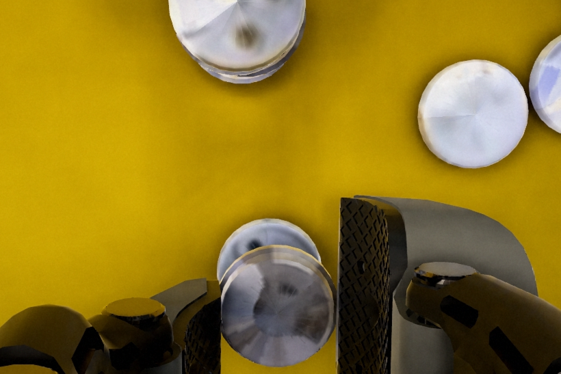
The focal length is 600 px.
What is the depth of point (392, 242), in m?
0.086
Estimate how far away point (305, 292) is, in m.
0.122
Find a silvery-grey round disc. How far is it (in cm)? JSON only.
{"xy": [263, 284], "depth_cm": 12.2}
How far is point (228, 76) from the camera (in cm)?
13.7
